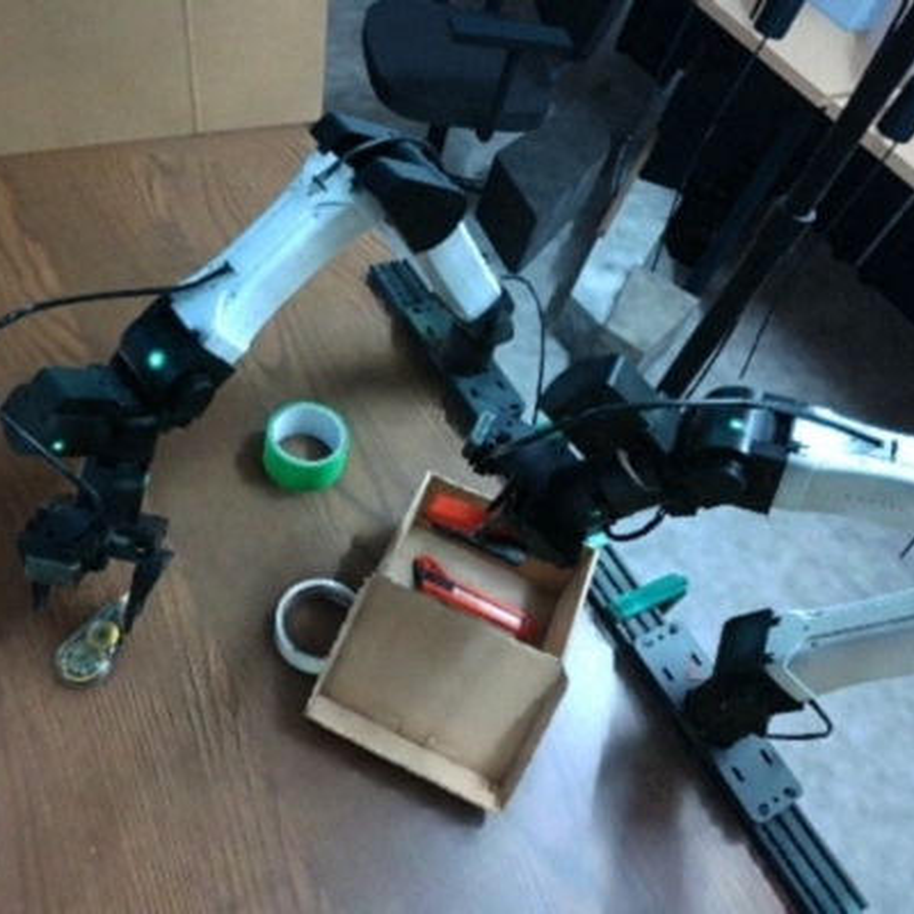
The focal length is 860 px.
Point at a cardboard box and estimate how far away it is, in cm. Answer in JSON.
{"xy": [483, 693], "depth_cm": 79.3}
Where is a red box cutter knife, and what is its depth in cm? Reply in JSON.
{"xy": [519, 624], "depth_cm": 90.3}
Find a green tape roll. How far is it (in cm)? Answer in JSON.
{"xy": [309, 414], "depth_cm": 97.7}
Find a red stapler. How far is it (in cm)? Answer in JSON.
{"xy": [449, 510], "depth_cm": 78.8}
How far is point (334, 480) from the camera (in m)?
0.974
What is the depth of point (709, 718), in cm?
82.1
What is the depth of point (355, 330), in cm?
112.1
